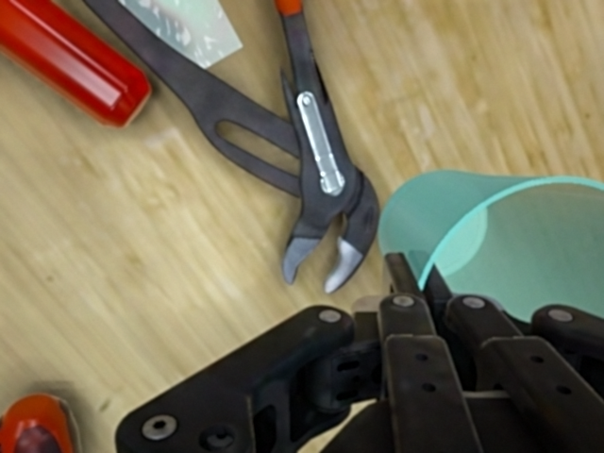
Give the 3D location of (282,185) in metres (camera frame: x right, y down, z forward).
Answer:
(-0.008, -0.017, 0.203)

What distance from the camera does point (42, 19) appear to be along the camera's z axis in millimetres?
162

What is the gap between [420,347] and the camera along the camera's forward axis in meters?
0.095

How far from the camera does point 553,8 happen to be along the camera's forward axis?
209mm

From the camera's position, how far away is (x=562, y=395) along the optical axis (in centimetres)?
8.2

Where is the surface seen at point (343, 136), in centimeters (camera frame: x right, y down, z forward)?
(1.8, -3.8, 21.2)

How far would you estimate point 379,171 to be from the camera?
0.219 meters

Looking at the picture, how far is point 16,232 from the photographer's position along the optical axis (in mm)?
203

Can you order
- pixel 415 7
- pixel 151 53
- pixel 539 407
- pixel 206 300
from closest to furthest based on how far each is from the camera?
pixel 539 407
pixel 151 53
pixel 415 7
pixel 206 300

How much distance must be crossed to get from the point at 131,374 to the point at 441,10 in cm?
20.7

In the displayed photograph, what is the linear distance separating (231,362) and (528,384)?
54 mm

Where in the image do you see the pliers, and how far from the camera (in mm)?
(316,138), 196 mm

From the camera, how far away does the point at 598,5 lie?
8.32 inches

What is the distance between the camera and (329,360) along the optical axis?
114 mm

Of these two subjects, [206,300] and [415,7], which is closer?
[415,7]

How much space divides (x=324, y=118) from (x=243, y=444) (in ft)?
0.462

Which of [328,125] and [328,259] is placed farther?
[328,259]

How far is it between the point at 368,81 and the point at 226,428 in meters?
0.160
